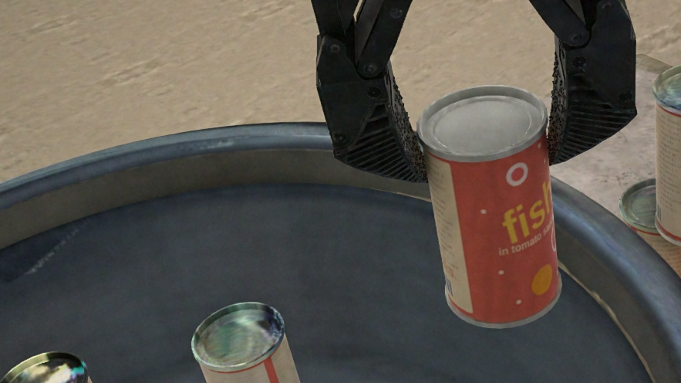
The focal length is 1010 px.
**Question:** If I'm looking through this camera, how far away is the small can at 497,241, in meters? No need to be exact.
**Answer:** 0.39

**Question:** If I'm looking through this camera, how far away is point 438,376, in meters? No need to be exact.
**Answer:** 0.61

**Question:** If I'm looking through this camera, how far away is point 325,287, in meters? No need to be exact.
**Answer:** 0.62

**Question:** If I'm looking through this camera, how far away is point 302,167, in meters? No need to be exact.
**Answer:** 0.60

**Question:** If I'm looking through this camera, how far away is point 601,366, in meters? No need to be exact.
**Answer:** 0.47

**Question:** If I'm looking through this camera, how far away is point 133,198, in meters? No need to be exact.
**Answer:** 0.62

